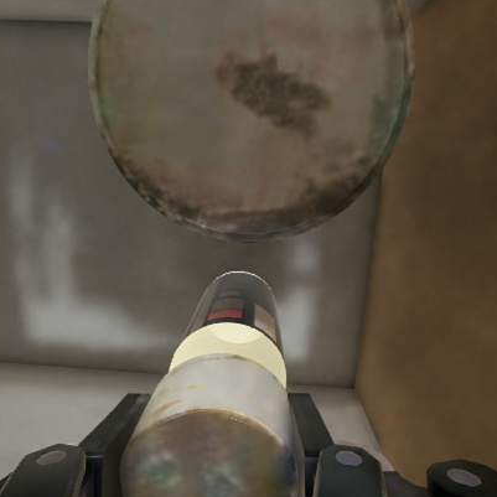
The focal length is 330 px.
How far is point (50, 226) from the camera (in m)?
0.240
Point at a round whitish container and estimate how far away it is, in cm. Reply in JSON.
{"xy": [294, 89], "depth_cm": 8.8}
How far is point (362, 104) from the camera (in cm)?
8.8
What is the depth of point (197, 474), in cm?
8.0
